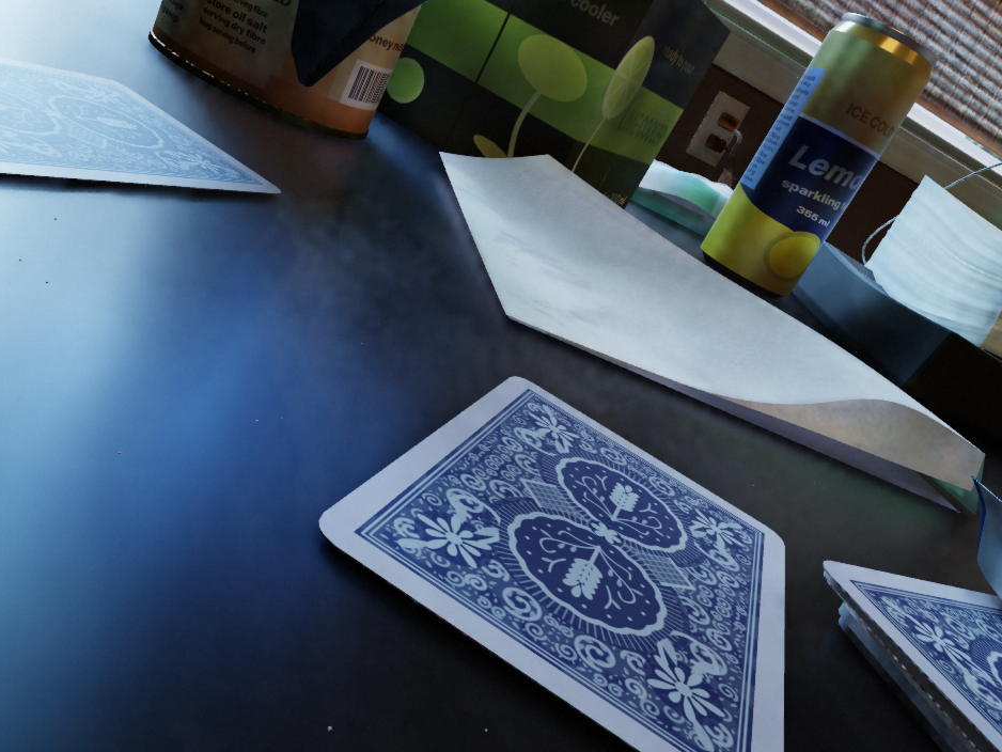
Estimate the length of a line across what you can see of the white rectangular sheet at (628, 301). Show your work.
True span ~ 18.6 cm
Opposite edges: (451, 185), (927, 498)
Span in pixels = sqrt((927 - 451)**2 + (498 - 185)**2) = 570 px
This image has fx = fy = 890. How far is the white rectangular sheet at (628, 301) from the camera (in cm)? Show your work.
Depth = focal length * true span / span in pixels = 890 * 18.6 / 570 = 29.0 cm
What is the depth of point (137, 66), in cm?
27.3
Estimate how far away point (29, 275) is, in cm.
13.0
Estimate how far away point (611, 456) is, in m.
0.171
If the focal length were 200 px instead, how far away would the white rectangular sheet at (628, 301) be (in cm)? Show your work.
Depth = focal length * true span / span in pixels = 200 * 18.6 / 570 = 6.5 cm
